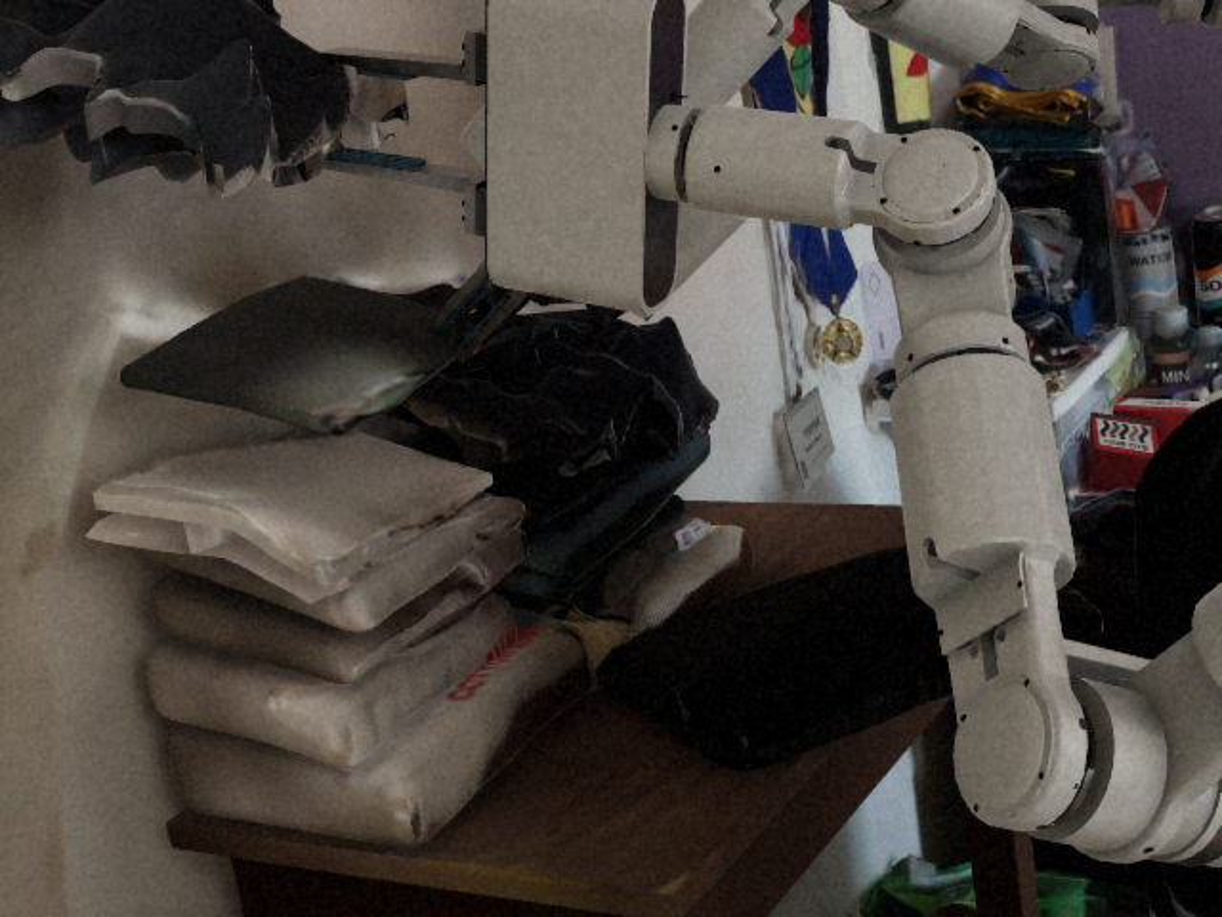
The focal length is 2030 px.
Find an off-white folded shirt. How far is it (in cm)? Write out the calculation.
Pixel: (310, 491)
Opposite edges: (112, 542), (467, 502)
Size in the image = √((467 − 112)² + (542 − 502)²) = 357 px
Real size ≈ 22.4 cm
Depth = focal length × real size / size in the image = 2030 × 22.4 / 357 = 127.4 cm
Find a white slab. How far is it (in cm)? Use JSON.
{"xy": [1062, 404], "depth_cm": 213.0}
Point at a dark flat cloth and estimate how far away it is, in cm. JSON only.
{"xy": [333, 358], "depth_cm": 120.7}
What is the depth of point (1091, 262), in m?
2.320
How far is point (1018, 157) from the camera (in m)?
2.308
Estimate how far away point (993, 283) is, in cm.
94.7
